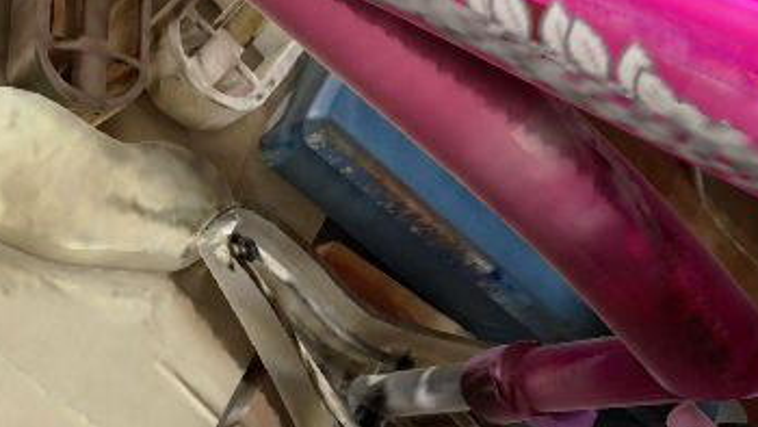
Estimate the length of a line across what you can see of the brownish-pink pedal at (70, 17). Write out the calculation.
Physical size ≈ 6.6 cm
Opposite edges: (10, 13), (149, 23)
Size in pixels = √((149 − 10)² + (23 − 13)²) = 139 px
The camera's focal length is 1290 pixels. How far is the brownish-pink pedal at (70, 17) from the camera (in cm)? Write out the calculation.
Distance = focal length × physical size ÷ size in pixels = 1290 × 6.6 ÷ 139 = 61.3 cm
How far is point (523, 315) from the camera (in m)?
0.684
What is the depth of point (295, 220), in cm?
68.4
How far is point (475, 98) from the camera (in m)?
0.356
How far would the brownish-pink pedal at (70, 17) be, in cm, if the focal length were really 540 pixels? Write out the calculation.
Distance = focal length × physical size ÷ size in pixels = 540 × 6.6 ÷ 139 = 25.6 cm
